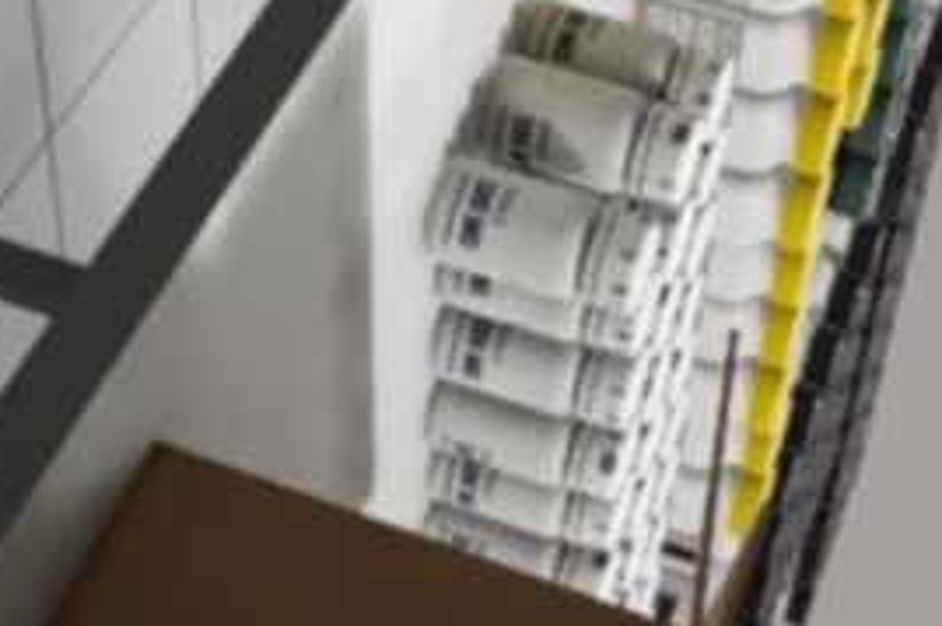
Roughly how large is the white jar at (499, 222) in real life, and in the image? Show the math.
Physical size ≈ 6.0 cm
Edges: (427, 200), (588, 251)
Size in the image = √((588 − 427)² + (251 − 200)²) = 169 px
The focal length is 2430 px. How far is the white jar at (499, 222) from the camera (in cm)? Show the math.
Distance = focal length × physical size ÷ size in the image = 2430 × 6.0 ÷ 169 = 86.3 cm
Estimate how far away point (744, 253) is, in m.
1.188
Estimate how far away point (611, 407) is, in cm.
90.5
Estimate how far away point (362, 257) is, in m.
0.805
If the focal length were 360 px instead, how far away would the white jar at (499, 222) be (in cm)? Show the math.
Distance = focal length × physical size ÷ size in the image = 360 × 6.0 ÷ 169 = 12.8 cm
